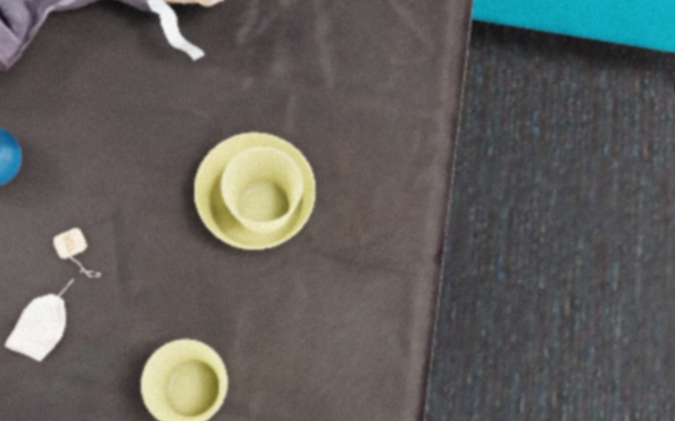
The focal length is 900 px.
depth to the white tea bag at <46, 317> - 34.8 inches
pixel <493, 362> depth - 57.9 inches
Euclidean distance pixel <293, 26> to the white tea bag at <46, 317> - 15.8 inches
